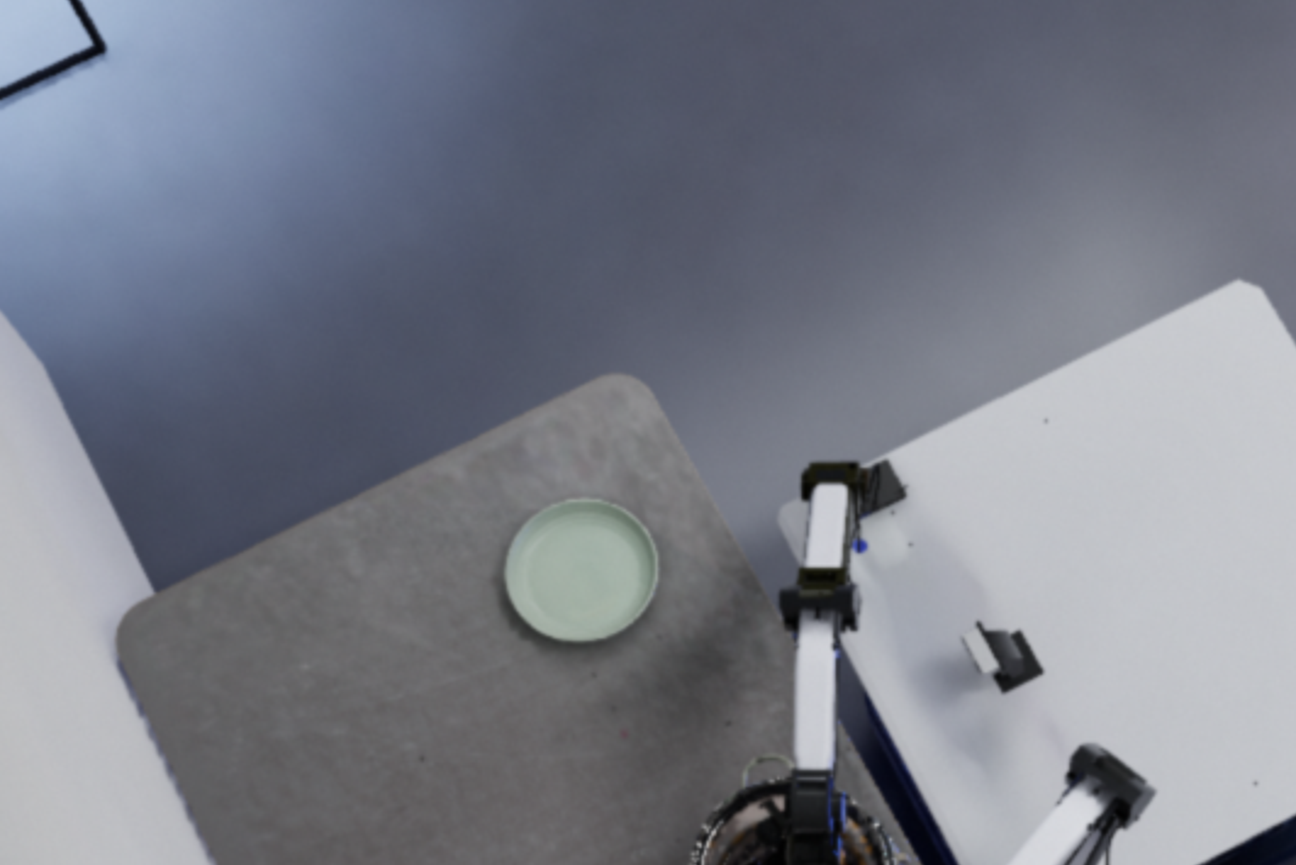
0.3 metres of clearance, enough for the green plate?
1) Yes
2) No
1)
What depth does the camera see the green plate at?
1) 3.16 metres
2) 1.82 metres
1)
